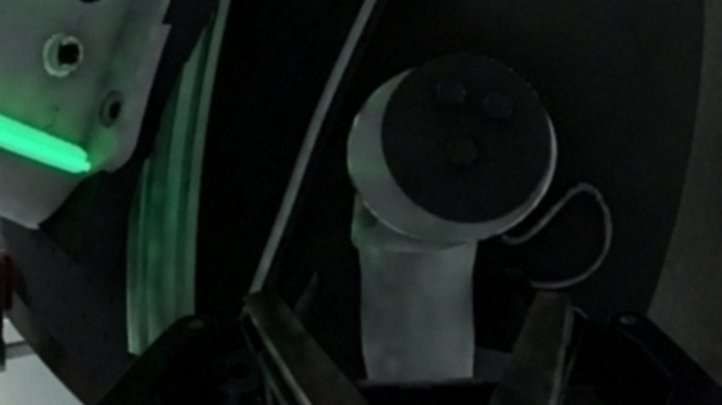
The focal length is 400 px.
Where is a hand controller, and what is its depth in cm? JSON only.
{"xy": [429, 178], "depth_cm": 13.4}
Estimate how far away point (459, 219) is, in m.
0.132
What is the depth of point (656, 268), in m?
0.150
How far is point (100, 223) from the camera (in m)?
0.149
